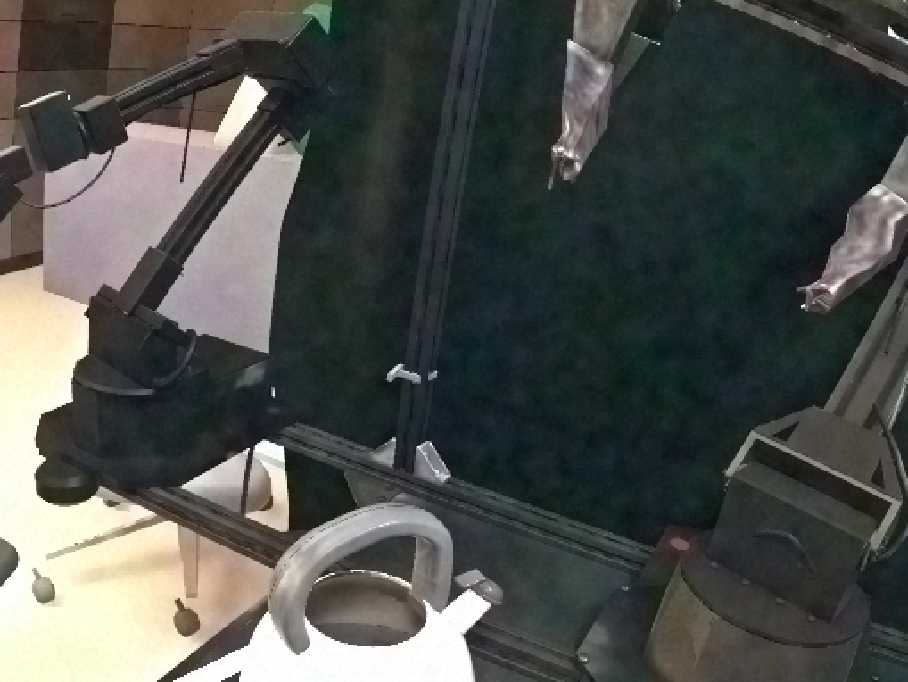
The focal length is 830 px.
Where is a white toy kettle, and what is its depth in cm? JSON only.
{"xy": [325, 654], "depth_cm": 36.0}
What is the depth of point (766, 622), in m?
0.442
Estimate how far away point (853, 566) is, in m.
0.433
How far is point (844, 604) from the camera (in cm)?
46.5
